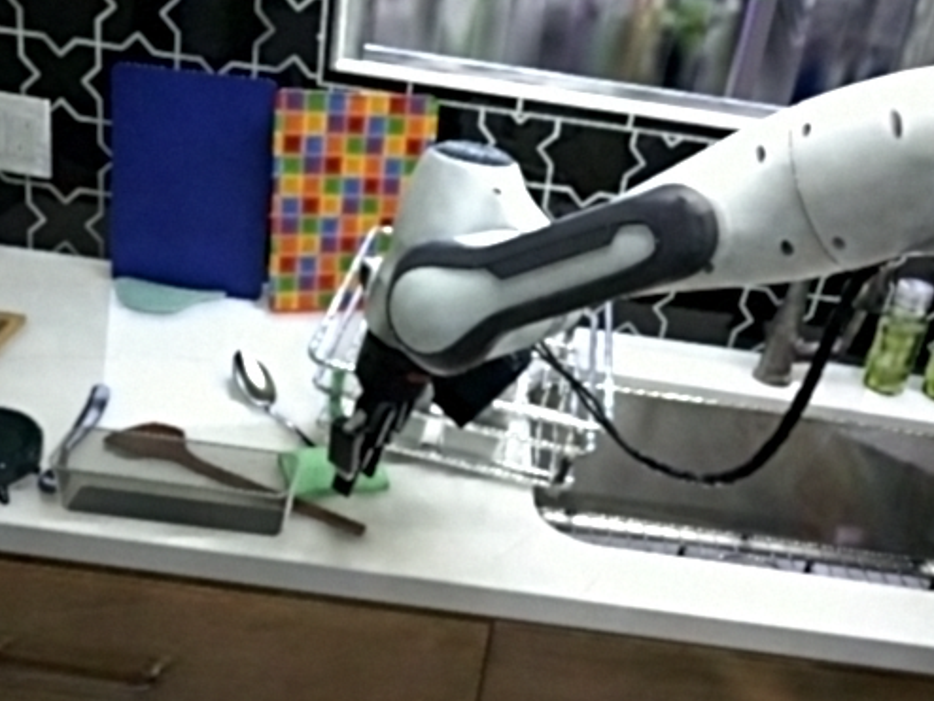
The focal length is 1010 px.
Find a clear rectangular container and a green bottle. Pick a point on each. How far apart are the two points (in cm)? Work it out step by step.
Clear rectangular container: pixel (99, 463), depth ≈ 102.3 cm
Green bottle: pixel (893, 341), depth ≈ 145.6 cm
Difference across the image ≈ 99.8 cm
Depth difference = 145.6 - 102.3 = 43.3 cm
Total distance = sqrt(difference across the image^2 + depth difference^2) = sqrt(99.8^2 + 43.3^2) = 108.8 cm
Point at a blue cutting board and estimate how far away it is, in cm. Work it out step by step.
Position in the image: (169, 231)
Edge pixels: (178, 288), (195, 72)
Size in the image = sqrt((195 - 178)^2 + (288 - 72)^2) = 217 px
Physical size ≈ 30.9 cm
Distance from the camera = focal length * physical size / size in the image = 1010 * 30.9 / 217 = 143.8 cm
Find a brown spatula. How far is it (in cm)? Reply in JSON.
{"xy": [307, 507], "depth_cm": 102.7}
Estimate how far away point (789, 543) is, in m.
1.51
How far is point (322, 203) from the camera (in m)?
1.40
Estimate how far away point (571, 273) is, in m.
0.66
